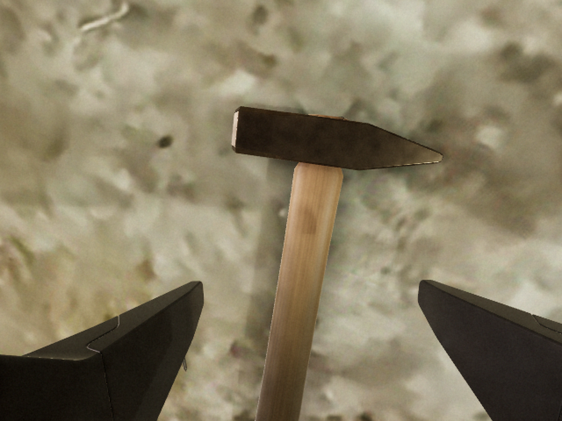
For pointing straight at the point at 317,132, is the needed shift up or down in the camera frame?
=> up
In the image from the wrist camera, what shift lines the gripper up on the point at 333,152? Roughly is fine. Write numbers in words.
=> right: one inch, up: two inches
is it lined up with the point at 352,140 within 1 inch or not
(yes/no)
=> no
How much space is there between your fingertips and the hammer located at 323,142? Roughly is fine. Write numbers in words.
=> three inches
